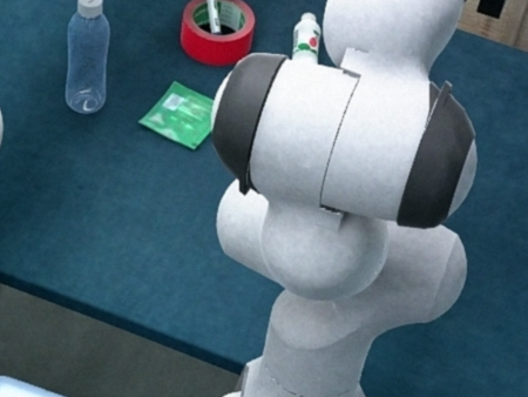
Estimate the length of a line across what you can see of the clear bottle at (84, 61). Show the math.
Real size ~ 4.9 cm
Endpoints: (68, 61), (105, 62)
Apparent size = sqrt((105 - 68)**2 + (62 - 61)**2) = 37 px
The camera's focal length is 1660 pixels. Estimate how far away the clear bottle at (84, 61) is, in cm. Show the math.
Distance = focal length * real size / apparent size = 1660 * 4.9 / 37 = 219.8 cm
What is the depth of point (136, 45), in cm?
235.1
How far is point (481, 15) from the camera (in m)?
2.570
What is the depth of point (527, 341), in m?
2.053
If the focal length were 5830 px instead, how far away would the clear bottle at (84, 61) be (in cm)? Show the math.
Distance = focal length * real size / apparent size = 5830 * 4.9 / 37 = 772.1 cm
